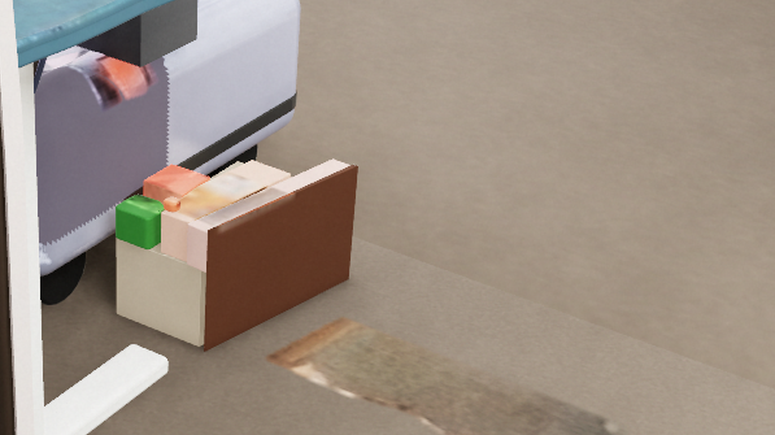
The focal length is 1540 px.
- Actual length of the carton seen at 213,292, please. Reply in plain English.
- About 0.40 meters, I think.
